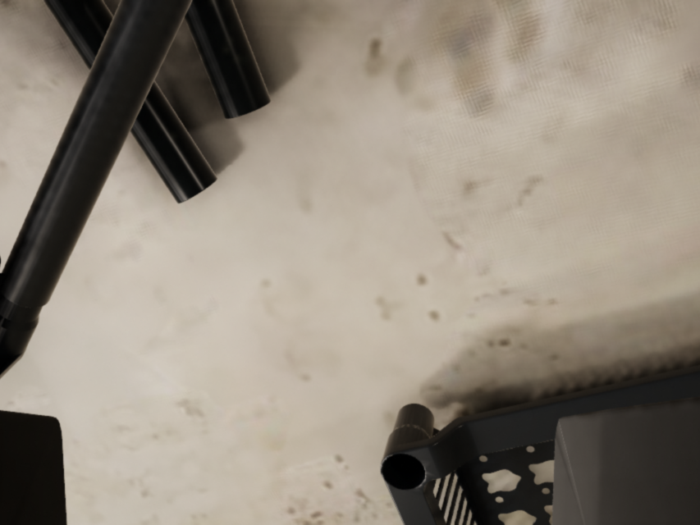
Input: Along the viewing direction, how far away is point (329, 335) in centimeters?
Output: approximately 36.9cm
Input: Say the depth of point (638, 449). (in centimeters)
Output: approximately 6.5cm
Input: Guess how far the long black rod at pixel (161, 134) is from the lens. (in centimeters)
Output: approximately 32.7cm
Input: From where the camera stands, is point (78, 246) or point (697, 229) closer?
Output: point (697, 229)
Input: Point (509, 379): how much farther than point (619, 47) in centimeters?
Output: approximately 5.9cm
